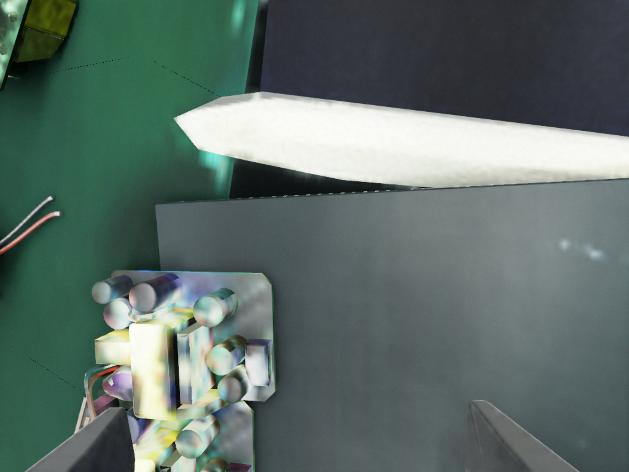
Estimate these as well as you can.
As the crow flies, the point at <398, 48> to the circuit board at <210, 333> is 9.0 cm.
In camera coordinates, the circuit board at <210, 333> has a depth of 16.2 cm.
In this image, the depth of the point at <562, 33> is roughly 14.2 cm.
The distance between the lens and the point at <331, 353> is 16.0 cm.
From the camera's viewpoint, the farther of the point at <554, 226> and the point at <202, 267> is the point at <202, 267>.
Measured from the camera, the point at <56, 346> is 18.9 cm away.
The depth of the point at <398, 48> is 15.1 cm.
